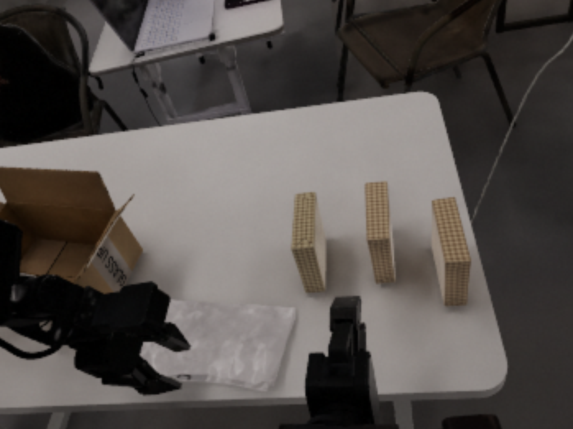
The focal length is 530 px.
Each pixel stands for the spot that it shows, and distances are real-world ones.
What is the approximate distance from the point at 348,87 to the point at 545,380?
1437 mm

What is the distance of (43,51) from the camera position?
1712 mm

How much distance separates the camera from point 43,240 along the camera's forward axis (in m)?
0.938

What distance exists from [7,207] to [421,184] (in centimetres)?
68.2

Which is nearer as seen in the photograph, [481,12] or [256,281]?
[256,281]

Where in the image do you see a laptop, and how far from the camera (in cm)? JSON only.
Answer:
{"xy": [140, 27], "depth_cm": 163.5}

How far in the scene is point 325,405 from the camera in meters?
0.451

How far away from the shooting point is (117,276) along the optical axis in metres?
0.819

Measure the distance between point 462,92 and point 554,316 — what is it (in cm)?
104.5

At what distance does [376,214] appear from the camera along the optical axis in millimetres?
703

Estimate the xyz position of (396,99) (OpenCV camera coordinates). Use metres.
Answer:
(0.211, -0.221, 1.014)

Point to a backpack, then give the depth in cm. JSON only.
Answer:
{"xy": [13, 74], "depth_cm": 167.3}

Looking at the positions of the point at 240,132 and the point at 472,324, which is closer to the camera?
the point at 472,324

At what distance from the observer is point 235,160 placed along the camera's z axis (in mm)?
989

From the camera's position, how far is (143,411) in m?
1.553

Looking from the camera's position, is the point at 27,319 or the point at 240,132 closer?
the point at 27,319

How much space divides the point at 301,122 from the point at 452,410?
865 millimetres

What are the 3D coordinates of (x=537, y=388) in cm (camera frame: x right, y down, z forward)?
(63.8, 44.1, 138.5)

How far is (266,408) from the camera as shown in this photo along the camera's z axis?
148.9 centimetres

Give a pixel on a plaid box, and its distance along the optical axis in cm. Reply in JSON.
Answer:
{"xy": [307, 242], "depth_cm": 69.1}
